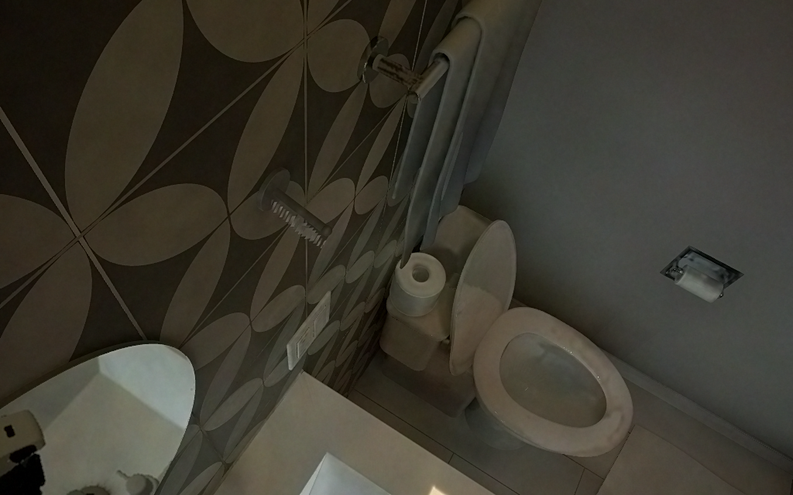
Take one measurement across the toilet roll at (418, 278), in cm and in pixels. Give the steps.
Real span ≈ 15.4 cm
Edge pixels: (407, 315), (427, 254)
Span in pixels = √((427 − 407)² + (315 − 254)²) = 64 px
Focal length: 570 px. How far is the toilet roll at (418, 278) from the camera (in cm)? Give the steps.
Depth = focal length × real span / span in pixels = 570 × 15.4 / 64 = 137.2 cm
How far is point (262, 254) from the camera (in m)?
0.590
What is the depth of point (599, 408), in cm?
164.2
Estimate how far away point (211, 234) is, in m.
0.470
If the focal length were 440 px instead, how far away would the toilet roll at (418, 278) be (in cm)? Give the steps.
Depth = focal length × real span / span in pixels = 440 × 15.4 / 64 = 105.9 cm
